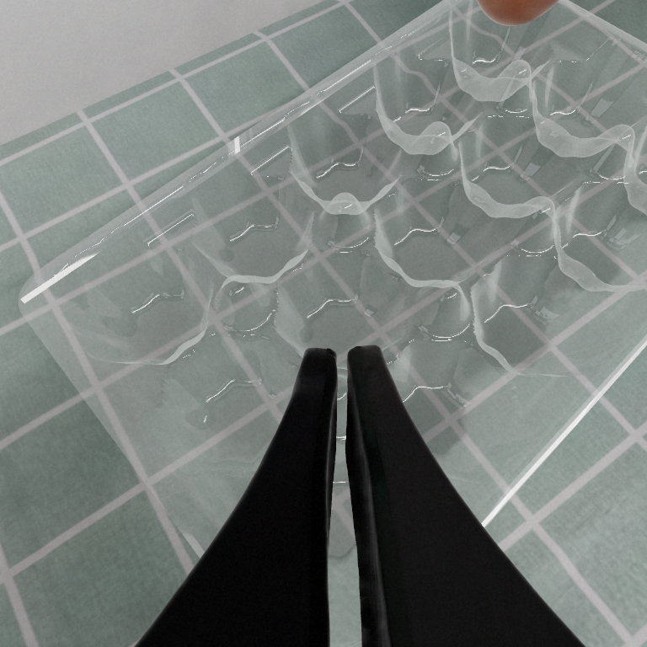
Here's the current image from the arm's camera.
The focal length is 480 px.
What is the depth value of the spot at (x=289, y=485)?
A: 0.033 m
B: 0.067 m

B: 0.067 m

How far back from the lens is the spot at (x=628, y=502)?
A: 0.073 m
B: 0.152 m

B: 0.152 m

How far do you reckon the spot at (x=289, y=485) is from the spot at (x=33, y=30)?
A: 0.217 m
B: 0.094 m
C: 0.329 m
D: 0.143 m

A: 0.217 m

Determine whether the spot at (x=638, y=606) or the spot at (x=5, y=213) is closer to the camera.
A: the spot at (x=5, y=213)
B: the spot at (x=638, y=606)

B: the spot at (x=638, y=606)

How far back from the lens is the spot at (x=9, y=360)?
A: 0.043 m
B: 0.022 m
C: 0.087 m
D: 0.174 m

D: 0.174 m

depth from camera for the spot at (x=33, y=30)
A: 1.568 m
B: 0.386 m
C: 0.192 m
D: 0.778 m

C: 0.192 m

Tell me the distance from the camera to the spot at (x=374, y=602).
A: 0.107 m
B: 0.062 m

B: 0.062 m

